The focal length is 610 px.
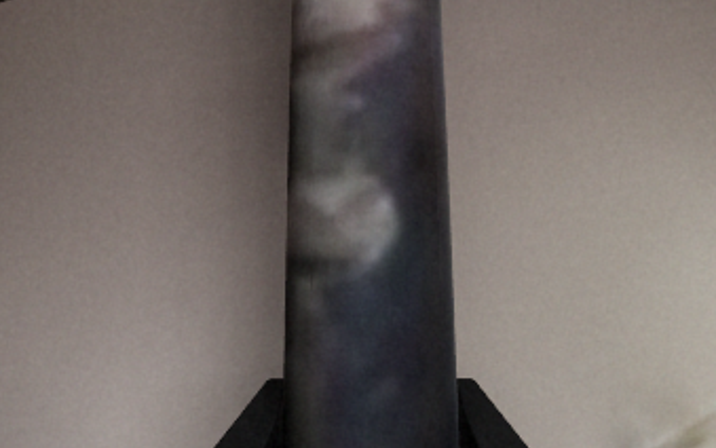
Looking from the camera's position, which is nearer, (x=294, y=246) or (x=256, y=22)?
(x=294, y=246)

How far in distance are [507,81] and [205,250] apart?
108 mm

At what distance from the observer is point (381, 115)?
122 millimetres

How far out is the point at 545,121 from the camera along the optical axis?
7.41 inches

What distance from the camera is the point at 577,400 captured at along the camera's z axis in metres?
0.168

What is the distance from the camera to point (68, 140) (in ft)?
0.620

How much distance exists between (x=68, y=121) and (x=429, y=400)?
14.5cm

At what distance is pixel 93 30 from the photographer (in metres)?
0.198

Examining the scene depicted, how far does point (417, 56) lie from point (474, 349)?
8.5cm

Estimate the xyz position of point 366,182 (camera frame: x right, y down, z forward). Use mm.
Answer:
(2, -8, 119)

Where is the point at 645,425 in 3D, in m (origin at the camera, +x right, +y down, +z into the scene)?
(0.078, 0.055, 0.166)

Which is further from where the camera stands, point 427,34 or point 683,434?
point 683,434

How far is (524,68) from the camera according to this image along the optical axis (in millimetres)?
193

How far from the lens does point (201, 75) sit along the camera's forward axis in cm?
19.4

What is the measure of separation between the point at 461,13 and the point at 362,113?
0.095 m

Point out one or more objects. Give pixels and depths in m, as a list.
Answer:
- mottled wooden bar (362, 273): 0.114 m

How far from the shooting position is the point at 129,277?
0.178 metres

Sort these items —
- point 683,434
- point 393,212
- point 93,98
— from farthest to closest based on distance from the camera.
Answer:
1. point 93,98
2. point 683,434
3. point 393,212
